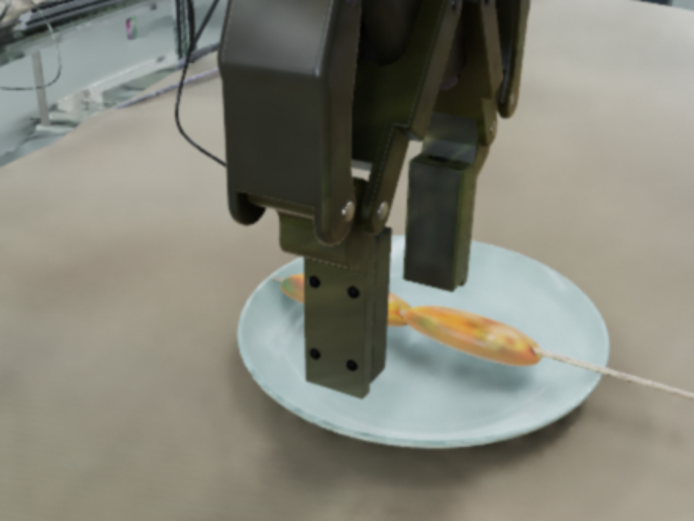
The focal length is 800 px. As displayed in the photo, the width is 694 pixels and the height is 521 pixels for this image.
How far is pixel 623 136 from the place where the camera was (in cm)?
76.7

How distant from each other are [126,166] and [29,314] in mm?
242

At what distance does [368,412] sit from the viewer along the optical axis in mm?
390

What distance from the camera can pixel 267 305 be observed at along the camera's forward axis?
1.479 ft

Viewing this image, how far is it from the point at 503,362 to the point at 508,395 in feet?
0.06

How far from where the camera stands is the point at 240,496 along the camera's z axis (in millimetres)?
347

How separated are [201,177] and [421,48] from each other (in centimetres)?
49.4

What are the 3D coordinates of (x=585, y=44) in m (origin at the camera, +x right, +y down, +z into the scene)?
(0.344, -0.325, 1.122)

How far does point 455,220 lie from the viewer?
0.27 meters

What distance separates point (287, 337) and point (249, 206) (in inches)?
10.14

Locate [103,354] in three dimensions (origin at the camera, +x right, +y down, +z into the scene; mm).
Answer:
(-141, 51, 446)

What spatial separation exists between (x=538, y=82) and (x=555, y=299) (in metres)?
0.53

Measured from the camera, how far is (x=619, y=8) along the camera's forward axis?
142.6 centimetres

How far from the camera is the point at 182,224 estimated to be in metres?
0.59

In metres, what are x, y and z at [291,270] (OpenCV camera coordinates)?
(-0.033, 0.006, 0.477)

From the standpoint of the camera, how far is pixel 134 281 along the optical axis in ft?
1.70

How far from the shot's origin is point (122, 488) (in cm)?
35.1
